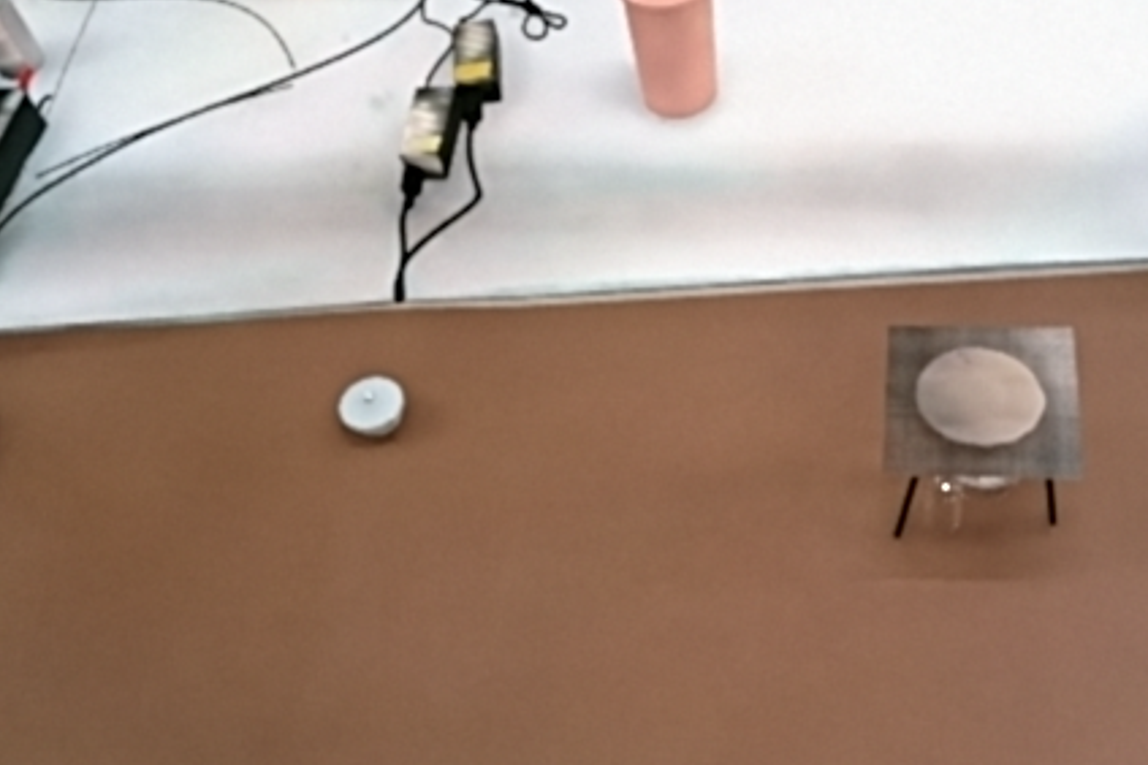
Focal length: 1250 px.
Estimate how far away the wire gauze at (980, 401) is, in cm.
81.4
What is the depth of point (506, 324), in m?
1.08
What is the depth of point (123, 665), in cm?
93.2
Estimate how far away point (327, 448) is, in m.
1.02
